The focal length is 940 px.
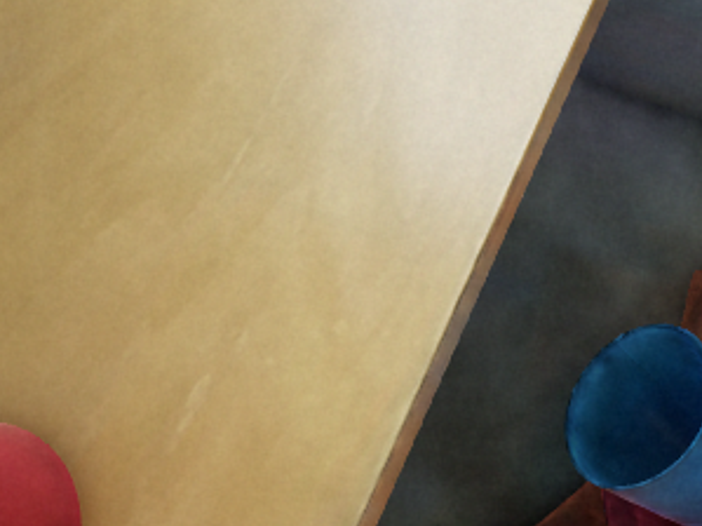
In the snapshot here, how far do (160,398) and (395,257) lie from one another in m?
0.083

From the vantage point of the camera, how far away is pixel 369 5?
34.4cm

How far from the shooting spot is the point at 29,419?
0.325 meters

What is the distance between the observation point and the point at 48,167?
13.94 inches

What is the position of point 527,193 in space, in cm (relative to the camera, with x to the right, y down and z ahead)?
(10.3, -4.0, 54.4)

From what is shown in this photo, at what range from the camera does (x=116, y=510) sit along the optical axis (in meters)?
0.308

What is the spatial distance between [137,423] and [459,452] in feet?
0.770

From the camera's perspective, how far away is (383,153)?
0.323 metres

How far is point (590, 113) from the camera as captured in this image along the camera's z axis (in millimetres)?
550

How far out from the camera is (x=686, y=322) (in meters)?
0.492

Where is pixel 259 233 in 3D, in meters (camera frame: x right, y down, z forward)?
(-0.028, -0.011, 0.326)

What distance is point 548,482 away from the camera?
49.3cm

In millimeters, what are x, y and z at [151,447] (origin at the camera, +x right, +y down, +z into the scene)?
(-57, 54, 312)

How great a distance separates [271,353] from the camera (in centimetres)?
31.1
